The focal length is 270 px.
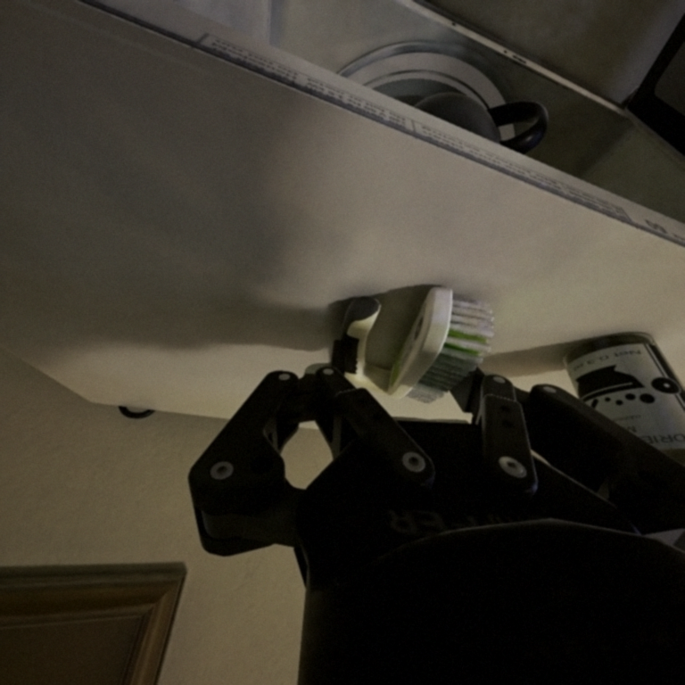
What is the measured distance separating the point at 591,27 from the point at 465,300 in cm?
35.5

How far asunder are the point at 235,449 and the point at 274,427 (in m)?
0.022

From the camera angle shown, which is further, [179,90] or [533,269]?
[533,269]

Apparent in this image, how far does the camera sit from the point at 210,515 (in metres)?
0.067

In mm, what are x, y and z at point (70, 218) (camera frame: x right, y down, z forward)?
(-105, -48, 105)

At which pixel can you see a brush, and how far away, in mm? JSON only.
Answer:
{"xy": [452, 351], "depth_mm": 121}

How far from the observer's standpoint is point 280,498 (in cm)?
7.2

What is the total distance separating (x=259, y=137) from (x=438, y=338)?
0.094m

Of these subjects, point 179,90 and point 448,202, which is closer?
point 179,90

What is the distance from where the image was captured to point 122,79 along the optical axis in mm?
70

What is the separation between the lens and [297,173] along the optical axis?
8.8cm

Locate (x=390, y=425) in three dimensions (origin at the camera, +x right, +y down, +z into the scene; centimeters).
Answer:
(1.4, 2.5, 8.1)

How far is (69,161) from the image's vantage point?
87 mm

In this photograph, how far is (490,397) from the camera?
9.8 cm

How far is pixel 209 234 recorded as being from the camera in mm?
109

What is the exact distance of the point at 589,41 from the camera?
0.264m

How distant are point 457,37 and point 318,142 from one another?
0.889 ft
